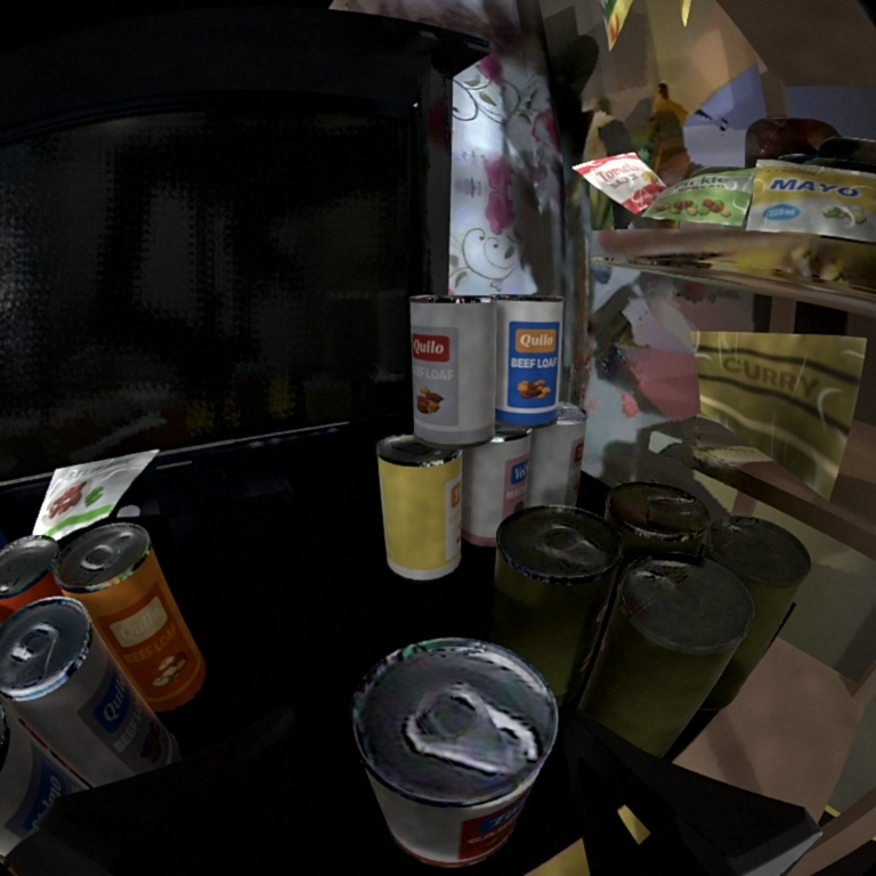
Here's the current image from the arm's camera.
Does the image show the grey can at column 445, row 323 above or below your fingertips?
In the image, the grey can at column 445, row 323 is above the fingertips.
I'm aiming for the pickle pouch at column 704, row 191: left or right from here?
Right, that's it.
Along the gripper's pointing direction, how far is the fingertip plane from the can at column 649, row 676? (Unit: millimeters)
Close to 13 mm.
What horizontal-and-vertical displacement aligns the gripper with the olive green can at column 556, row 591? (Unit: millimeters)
Move 45 mm right and 22 mm up to align with the olive green can at column 556, row 591.
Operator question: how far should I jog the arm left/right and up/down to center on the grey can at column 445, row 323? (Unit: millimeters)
That's 6 mm right and 129 mm up.
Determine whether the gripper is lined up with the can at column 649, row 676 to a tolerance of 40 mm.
No.
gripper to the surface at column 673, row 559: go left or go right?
Right.
